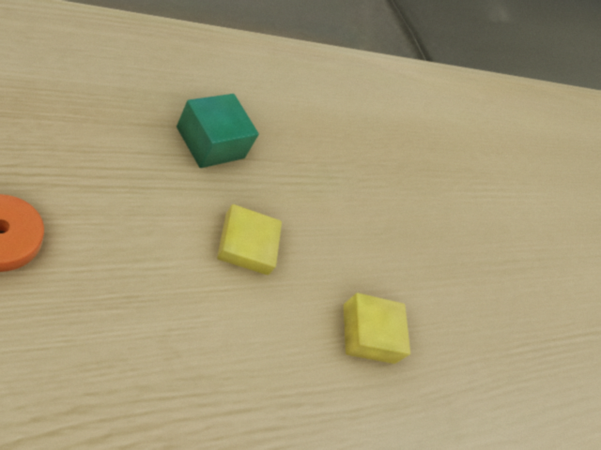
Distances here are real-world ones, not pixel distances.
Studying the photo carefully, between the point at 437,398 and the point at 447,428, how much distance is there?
0.055 ft

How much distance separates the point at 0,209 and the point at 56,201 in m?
0.030

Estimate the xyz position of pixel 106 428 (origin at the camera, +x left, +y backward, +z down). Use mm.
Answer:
(83, -251, 87)

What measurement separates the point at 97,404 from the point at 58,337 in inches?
1.38

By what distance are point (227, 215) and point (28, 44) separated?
15.3 centimetres

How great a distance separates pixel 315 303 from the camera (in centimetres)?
33.2

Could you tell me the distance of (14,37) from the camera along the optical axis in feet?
1.111

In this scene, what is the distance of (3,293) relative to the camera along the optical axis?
0.262 m

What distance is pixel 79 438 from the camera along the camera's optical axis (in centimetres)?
24.4

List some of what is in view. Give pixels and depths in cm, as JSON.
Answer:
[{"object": "yellow block", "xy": [384, 318], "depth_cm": 32.7}, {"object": "green cube", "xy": [222, 133], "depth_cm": 33.5}]

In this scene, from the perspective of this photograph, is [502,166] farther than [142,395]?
Yes

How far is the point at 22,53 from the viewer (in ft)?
1.099

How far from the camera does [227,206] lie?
34.1 cm

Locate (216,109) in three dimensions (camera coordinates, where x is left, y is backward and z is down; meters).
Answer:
(0.049, -0.343, -0.068)

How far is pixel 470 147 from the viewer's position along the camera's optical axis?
48.0cm

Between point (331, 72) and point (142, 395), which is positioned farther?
point (331, 72)

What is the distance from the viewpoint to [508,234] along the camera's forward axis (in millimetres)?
441
